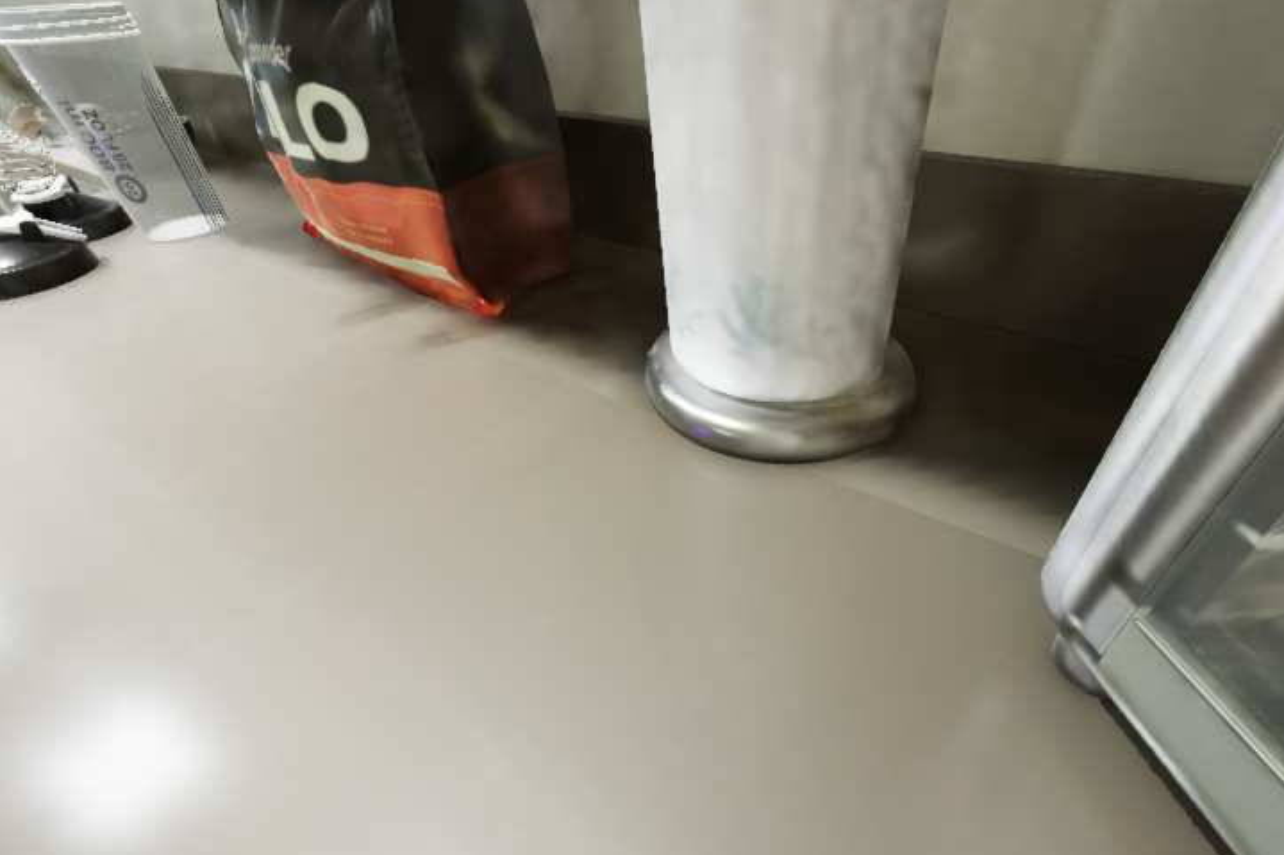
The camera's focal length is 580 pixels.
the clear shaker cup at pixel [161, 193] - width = 8.9 centimeters
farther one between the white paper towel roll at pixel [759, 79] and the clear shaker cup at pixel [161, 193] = the clear shaker cup
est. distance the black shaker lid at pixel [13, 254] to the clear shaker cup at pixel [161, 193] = 11.5 centimeters
